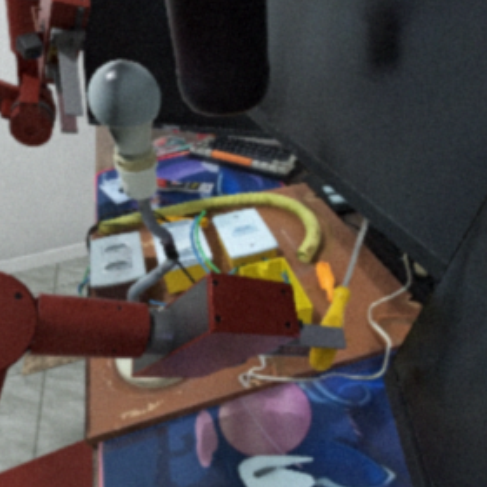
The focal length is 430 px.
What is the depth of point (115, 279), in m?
0.607
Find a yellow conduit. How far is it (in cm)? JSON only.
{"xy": [244, 200], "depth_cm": 83.7}
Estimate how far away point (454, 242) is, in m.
0.343
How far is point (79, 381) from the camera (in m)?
1.484
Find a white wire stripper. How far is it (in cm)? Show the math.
Pixel: (266, 475)
Endpoints: (240, 480), (313, 480)
Apparent span = 313 - 240 = 73 px
Real span ≈ 7.1 cm
Depth = focal length * real span / apparent span = 430 * 7.1 / 73 = 41.8 cm
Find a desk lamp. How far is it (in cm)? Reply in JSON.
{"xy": [131, 96], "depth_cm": 35.5}
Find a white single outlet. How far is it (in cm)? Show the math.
Pixel: (235, 237)
Endpoints: (219, 244), (270, 231)
Apparent span = sqrt((270 - 219)^2 + (244 - 231)^2) = 53 px
Real span ≈ 8.1 cm
Depth = focal length * real span / apparent span = 430 * 8.1 / 53 = 65.7 cm
